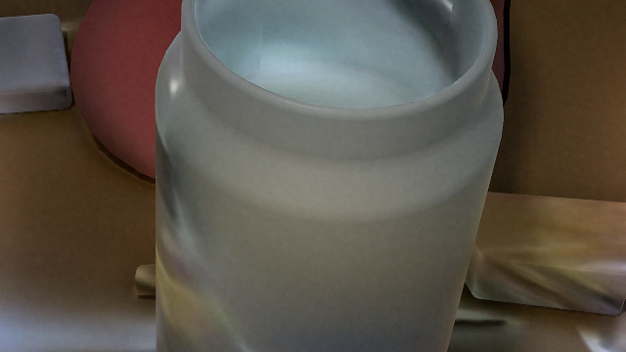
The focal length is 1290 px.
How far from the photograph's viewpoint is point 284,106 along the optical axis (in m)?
0.27

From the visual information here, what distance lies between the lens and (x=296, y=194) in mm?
281

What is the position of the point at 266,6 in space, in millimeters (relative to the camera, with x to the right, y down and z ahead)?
(-12, -43, 330)

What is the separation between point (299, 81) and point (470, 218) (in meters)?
0.06

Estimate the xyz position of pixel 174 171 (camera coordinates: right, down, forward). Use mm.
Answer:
(-32, -1, 300)

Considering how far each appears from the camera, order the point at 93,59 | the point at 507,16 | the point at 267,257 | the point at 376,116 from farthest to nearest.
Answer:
the point at 93,59, the point at 507,16, the point at 267,257, the point at 376,116

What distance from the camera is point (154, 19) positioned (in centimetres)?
50.8

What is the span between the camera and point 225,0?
1.041ft

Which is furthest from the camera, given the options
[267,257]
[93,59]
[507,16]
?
[93,59]

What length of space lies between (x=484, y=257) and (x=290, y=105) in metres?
0.18

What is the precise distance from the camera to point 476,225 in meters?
0.32

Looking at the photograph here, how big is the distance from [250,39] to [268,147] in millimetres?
62

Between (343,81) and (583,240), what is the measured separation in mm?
141

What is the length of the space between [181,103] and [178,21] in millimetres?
219

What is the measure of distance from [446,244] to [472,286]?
0.15 m

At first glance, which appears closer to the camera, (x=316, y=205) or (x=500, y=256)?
(x=316, y=205)

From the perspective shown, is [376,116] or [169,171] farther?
[169,171]

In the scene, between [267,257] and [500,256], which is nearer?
[267,257]

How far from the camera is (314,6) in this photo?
335 mm

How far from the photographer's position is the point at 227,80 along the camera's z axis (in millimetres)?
275

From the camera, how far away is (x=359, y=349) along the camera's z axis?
1.041 feet

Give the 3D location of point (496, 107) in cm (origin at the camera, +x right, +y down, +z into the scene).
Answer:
(4.3, -1.6, 30.6)

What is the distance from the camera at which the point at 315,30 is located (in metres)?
0.34
